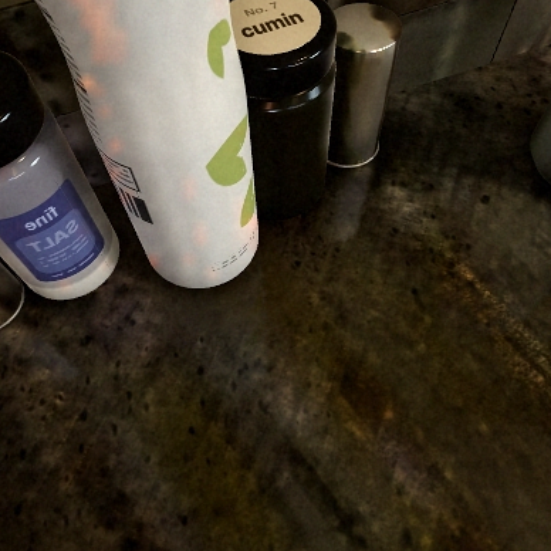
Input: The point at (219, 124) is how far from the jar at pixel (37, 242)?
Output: approx 3.3 inches
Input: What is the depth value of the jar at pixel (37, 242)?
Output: 7.1 inches from the camera.
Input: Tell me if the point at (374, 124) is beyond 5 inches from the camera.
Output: yes
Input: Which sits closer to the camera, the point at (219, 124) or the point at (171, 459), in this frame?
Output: The point at (219, 124) is closer to the camera.
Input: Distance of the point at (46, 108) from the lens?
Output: Looks like 6.6 inches.
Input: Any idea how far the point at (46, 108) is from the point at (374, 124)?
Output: About 5.5 inches apart.
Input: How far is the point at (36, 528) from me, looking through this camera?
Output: Approximately 7.0 inches.
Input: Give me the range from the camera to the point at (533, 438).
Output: It's roughly 7.5 inches from the lens.
